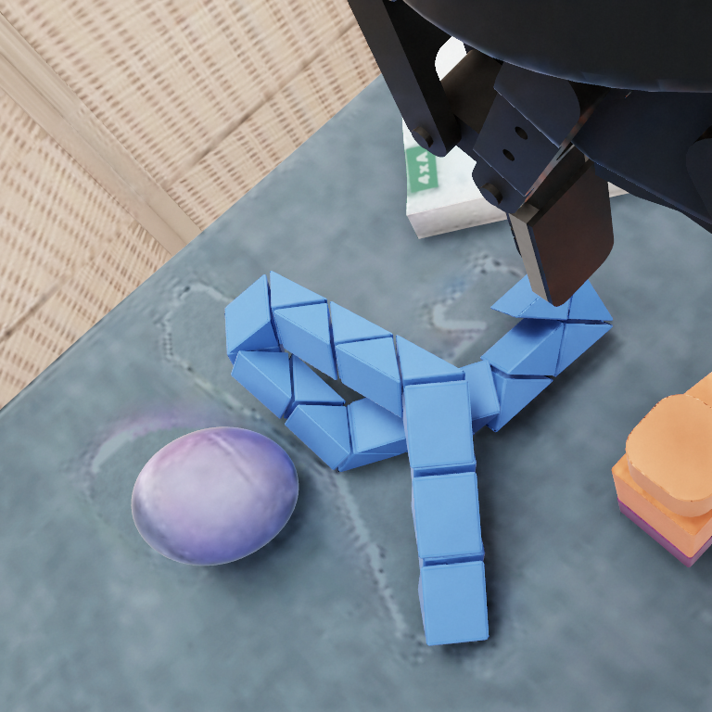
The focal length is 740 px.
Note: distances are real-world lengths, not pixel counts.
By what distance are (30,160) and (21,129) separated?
39 mm

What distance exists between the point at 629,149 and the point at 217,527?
23.2 cm

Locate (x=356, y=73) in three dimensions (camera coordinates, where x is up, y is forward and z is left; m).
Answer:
(0.428, 1.119, -0.001)

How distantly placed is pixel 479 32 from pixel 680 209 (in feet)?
0.209

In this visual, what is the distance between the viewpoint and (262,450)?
30.6 centimetres

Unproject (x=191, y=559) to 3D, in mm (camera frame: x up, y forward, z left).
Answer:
(-83, 301, 67)

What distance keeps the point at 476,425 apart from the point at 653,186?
0.664ft

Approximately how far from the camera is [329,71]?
43.24 inches

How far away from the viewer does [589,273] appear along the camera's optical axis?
18.1 centimetres

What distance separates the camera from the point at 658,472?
8.38 inches

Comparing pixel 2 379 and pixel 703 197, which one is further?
pixel 2 379

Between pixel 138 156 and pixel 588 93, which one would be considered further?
pixel 138 156

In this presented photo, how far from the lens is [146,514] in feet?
0.975

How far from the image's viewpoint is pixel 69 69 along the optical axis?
3.109 ft

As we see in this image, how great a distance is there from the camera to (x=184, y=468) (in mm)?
295

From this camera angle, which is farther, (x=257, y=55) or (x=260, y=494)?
(x=257, y=55)

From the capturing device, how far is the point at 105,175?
42.11 inches

